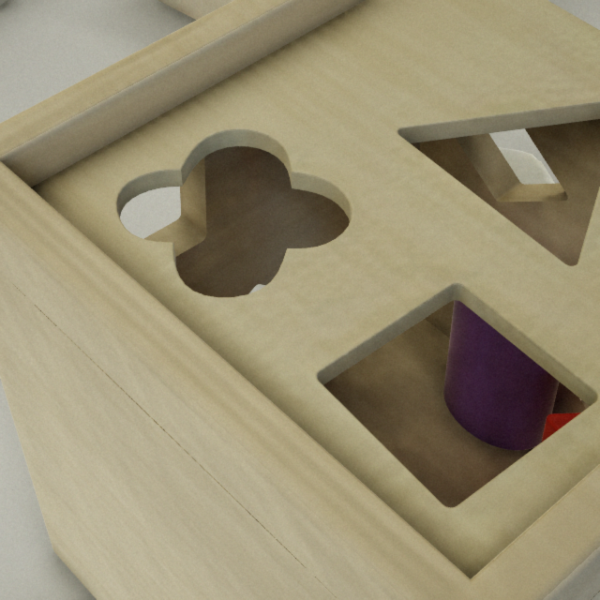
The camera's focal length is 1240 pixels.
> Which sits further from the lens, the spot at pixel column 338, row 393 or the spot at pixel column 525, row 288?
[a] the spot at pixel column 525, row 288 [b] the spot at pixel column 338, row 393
b
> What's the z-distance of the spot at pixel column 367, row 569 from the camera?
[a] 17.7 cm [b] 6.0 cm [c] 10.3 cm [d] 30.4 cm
a
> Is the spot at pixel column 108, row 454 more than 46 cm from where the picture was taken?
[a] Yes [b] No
b
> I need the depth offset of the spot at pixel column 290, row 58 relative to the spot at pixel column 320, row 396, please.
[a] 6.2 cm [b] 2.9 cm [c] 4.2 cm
a
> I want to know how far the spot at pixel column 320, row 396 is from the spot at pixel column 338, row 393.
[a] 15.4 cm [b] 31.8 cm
a
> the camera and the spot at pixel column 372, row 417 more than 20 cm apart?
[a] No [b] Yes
b
